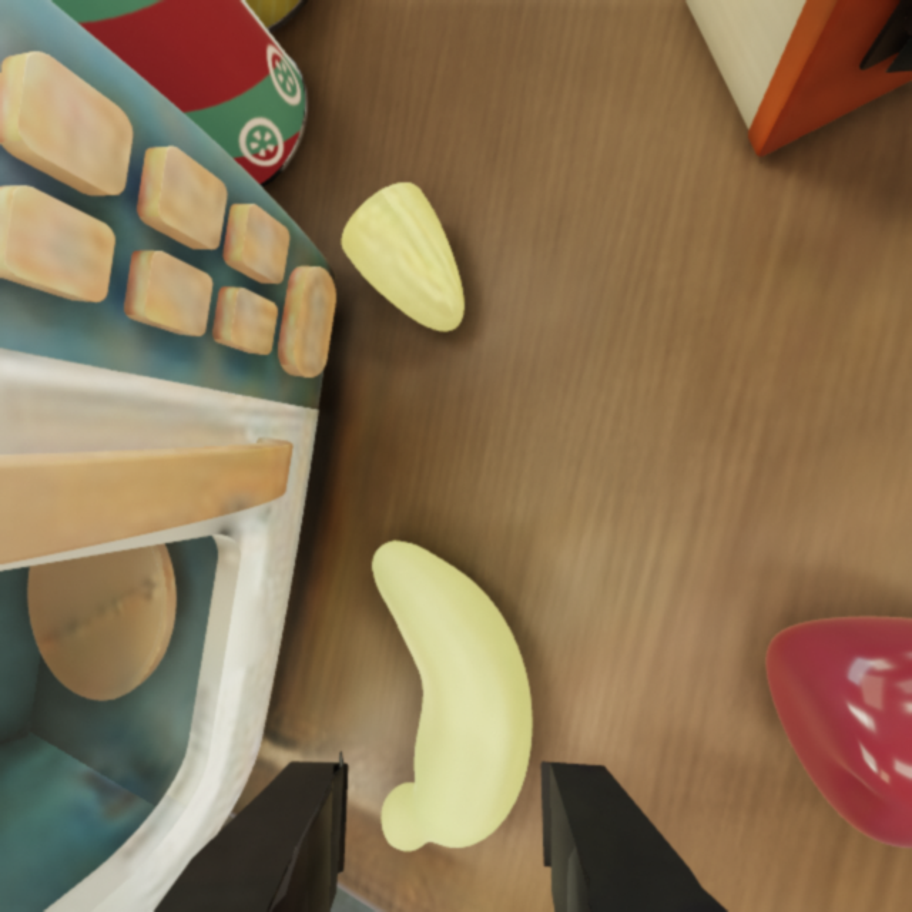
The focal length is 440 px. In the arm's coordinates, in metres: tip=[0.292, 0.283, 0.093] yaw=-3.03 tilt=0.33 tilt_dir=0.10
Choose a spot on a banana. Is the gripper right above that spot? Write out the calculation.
Banana: at (469, 690)
Spot straight below the gripper: (485, 715)
Offset right in the image ≈ -0.004 m
Offset up in the image ≈ 0.007 m
Image right, in the arm's axes = (cos(yaw), sin(yaw)) = (cos(-3.03), sin(-3.03)) = (-0.994, -0.111)
Image up, in the arm's axes = (-sin(yaw), cos(yaw)) = (0.111, -0.994)
Move = offset right × image right + offset up × image up = -0.004 × (-0.994, -0.111) + 0.007 × (0.111, -0.994) = (0.005, -0.007) m
Target = tip + move = (0.292, 0.283) + (0.005, -0.007) = (0.297, 0.276) m
Distance to move = √(0.005² + (-0.007)²) = 0.009 m
Lined up (within 0.02 m)? 0.009 < 0.02, so yes
